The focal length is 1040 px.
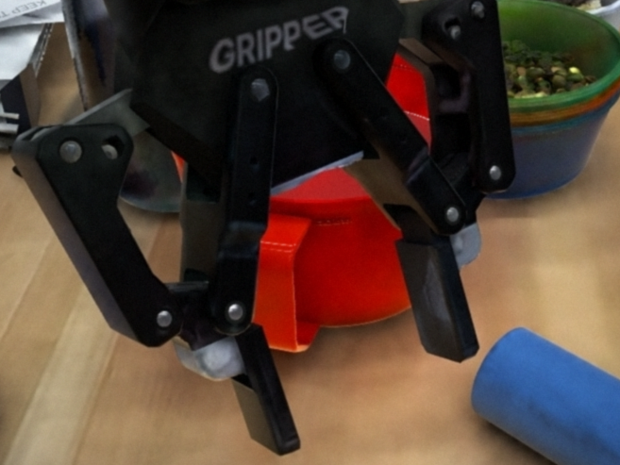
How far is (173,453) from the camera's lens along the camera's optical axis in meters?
0.397

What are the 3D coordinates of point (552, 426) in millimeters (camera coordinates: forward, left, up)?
(361, -85, -68)

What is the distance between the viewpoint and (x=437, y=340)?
1.030ft

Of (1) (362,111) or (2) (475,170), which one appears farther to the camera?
(2) (475,170)

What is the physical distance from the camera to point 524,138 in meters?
0.490

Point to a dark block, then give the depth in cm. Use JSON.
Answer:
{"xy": [21, 92], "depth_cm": 58.2}

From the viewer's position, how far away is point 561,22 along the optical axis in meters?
0.563

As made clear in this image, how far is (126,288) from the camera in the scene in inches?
9.90

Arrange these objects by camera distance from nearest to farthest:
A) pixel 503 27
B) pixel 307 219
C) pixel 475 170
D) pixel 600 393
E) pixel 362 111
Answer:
1. pixel 362 111
2. pixel 475 170
3. pixel 600 393
4. pixel 307 219
5. pixel 503 27

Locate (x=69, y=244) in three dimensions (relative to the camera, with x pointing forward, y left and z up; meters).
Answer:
(0.260, 0.060, -0.003)

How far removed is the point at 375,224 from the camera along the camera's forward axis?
0.400m

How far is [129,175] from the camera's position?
0.516 meters

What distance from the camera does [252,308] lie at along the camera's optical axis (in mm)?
268

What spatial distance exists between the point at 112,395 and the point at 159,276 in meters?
0.079

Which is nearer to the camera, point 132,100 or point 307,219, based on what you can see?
point 132,100

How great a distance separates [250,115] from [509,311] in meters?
0.229

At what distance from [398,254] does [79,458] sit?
0.162m

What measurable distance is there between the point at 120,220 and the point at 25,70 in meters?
0.379
